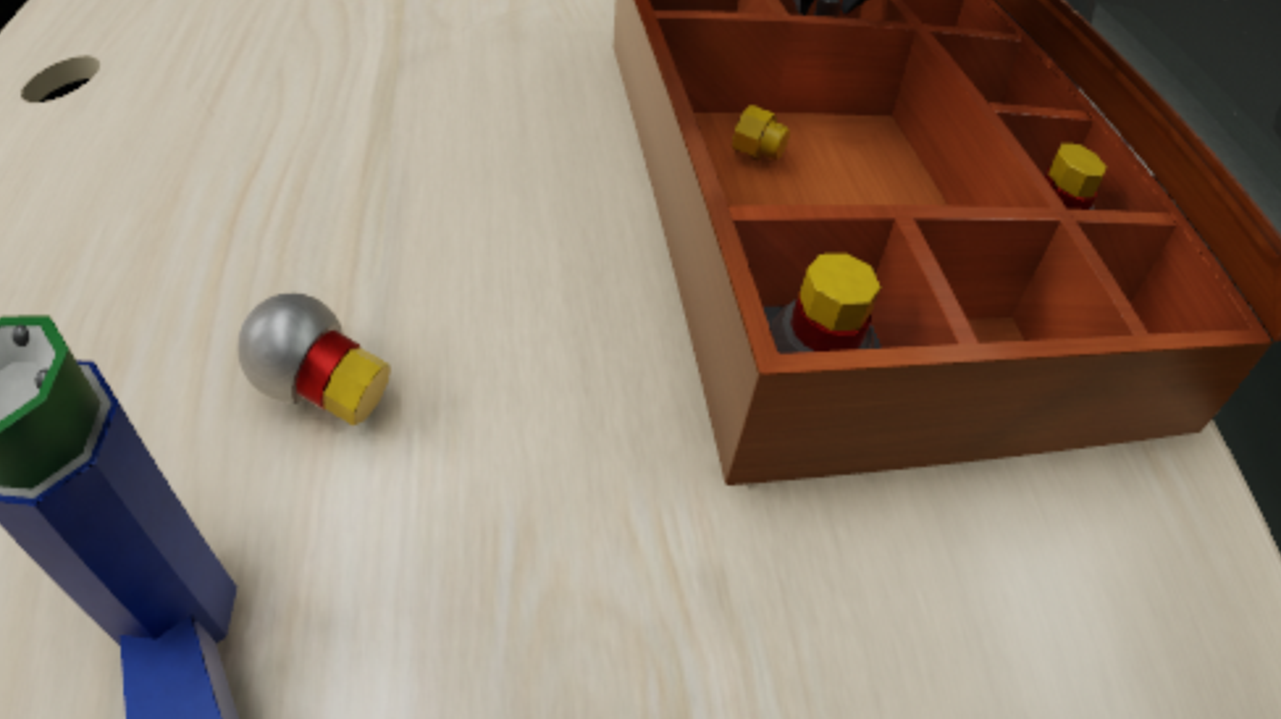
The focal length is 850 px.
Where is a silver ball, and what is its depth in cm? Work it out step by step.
Location: (284, 337)
Edges: (265, 395), (322, 302)
Size in the image = sqrt((322 - 265)^2 + (395 - 302)^2) = 109 px
Real size: about 3.3 cm
Distance = focal length * real size / size in the image = 850 * 3.3 / 109 = 25.7 cm
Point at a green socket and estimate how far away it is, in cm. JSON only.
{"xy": [6, 389], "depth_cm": 14.1}
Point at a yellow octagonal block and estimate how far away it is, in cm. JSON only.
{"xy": [350, 394], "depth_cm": 24.1}
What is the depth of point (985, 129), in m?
0.291
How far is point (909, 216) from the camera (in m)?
0.247
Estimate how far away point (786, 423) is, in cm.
22.0
